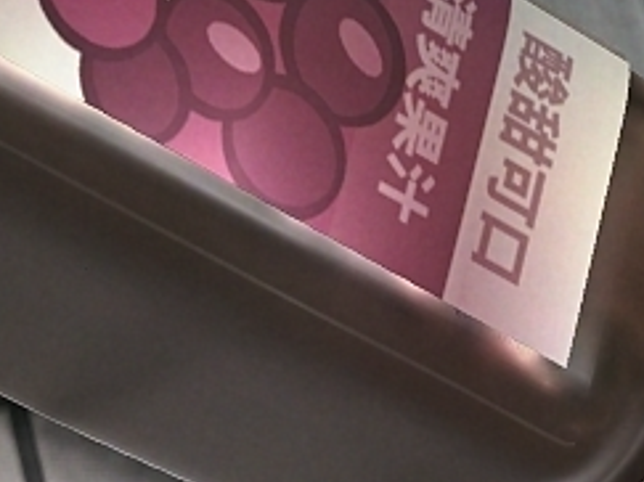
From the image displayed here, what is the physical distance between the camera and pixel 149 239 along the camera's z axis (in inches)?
14.15

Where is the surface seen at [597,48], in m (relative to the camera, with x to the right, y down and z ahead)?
(0.031, -0.021, 0.399)

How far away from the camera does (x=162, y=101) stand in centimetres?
36.0

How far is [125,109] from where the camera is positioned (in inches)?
14.07

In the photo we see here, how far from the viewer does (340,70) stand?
1.230 ft

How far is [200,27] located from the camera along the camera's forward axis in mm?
365

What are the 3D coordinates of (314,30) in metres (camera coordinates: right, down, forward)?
(-0.001, -0.022, 0.374)

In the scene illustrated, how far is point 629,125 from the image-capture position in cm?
39.9

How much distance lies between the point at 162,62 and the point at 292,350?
3.3 centimetres

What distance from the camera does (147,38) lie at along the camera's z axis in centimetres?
36.1

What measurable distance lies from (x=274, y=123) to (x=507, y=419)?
4.1cm

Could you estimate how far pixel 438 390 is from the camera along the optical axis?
0.377 metres

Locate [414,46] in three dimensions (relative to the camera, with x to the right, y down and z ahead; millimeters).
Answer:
(10, -21, 382)

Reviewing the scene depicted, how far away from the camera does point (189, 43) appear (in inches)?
14.33
